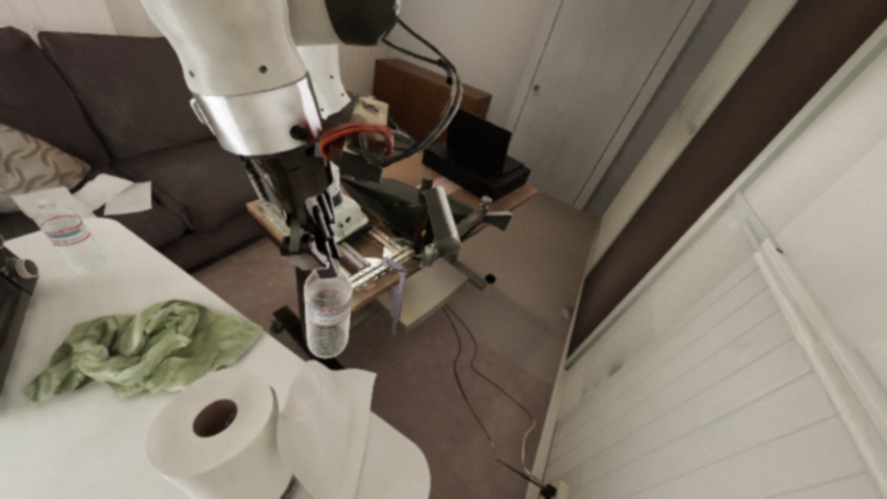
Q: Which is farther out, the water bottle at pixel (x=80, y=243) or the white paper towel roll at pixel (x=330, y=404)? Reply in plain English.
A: The water bottle is the farther one.
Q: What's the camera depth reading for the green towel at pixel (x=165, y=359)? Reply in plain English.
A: 24.9 in.
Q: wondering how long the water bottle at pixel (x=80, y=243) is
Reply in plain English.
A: Around 6.8 in, longest side.
